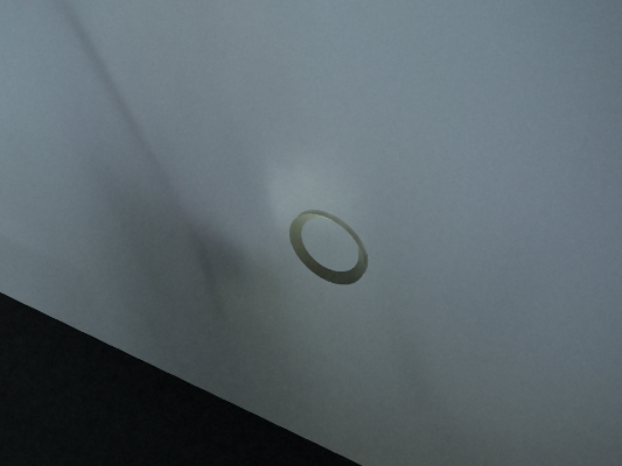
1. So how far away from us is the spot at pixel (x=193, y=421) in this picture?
The spot at pixel (x=193, y=421) sits about 567 millimeters away.
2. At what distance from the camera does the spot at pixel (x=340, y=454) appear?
543 millimeters or so.
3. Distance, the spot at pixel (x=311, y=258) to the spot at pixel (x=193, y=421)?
Estimated: 187 millimeters.
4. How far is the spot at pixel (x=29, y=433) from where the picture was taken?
I'd estimate 563 millimeters.
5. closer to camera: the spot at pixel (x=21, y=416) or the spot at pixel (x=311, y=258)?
The closer one is the spot at pixel (x=311, y=258).
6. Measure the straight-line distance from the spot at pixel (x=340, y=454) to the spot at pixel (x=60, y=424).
Close to 192 millimeters.
